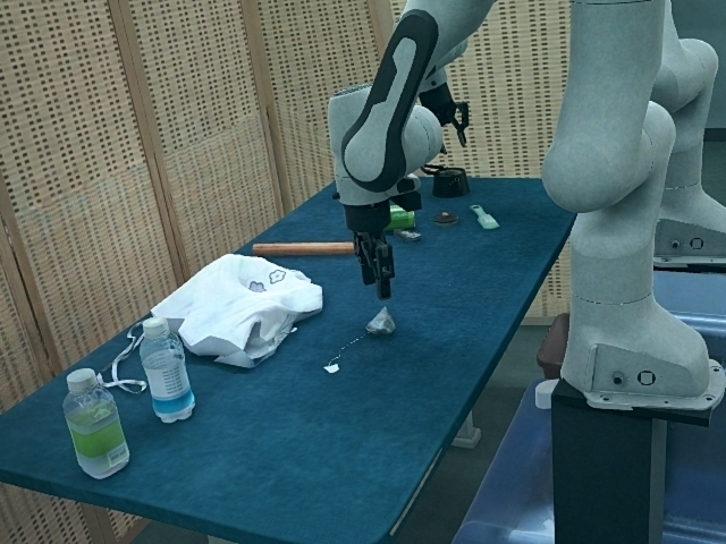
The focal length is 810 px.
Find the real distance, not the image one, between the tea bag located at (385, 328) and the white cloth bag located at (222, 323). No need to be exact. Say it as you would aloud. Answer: One foot
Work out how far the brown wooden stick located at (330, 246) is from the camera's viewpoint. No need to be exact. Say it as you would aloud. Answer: Six feet
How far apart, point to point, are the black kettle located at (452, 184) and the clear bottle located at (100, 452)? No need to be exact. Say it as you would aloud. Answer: Four feet
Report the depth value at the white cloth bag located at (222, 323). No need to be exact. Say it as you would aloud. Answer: Five feet
